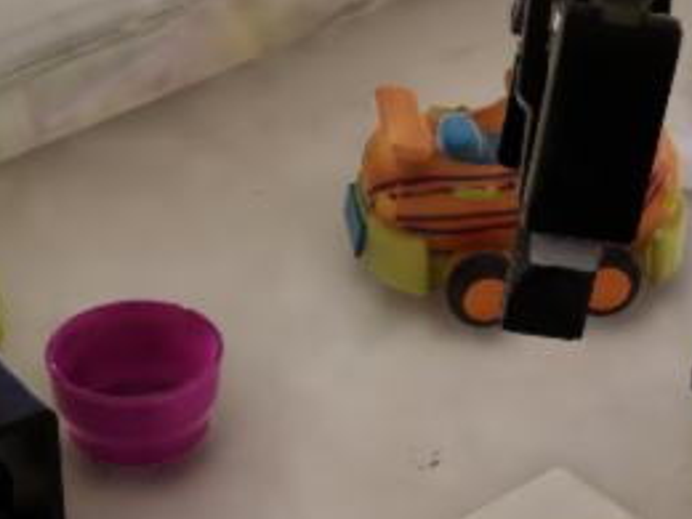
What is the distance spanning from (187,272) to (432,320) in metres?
0.095

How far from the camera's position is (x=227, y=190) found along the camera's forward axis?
101.1cm

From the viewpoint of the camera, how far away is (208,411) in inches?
33.83

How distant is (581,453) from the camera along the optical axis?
867mm

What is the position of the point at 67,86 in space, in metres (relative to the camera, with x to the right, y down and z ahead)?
(-0.110, -0.068, 1.038)

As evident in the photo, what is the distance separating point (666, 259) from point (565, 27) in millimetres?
361

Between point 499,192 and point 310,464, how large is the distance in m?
0.125

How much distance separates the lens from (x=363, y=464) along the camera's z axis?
2.836ft

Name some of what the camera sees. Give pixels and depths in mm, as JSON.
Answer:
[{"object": "magenta cup", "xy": [145, 405], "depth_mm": 838}]

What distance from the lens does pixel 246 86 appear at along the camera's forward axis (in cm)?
108.1

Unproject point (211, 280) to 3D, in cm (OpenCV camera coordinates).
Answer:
(-4.9, 0.8, 95.8)

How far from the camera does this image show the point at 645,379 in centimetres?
90.2

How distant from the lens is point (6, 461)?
0.812 metres

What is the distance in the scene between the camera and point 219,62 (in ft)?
3.571
